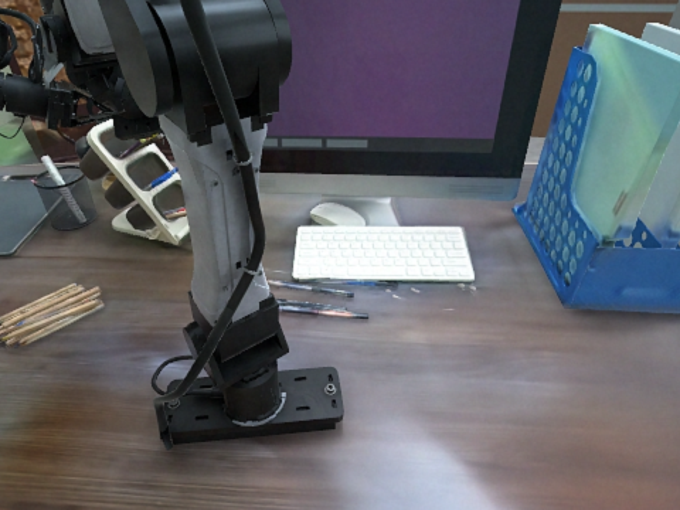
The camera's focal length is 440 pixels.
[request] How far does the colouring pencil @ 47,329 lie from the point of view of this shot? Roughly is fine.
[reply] 60 cm.
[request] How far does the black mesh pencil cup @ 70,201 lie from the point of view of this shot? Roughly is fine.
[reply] 79 cm.
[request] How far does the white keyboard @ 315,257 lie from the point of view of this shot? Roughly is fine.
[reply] 73 cm.
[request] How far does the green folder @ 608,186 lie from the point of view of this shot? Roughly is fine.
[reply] 60 cm.
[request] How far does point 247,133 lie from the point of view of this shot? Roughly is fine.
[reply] 29 cm.
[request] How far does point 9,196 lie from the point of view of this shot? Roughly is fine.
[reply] 90 cm.
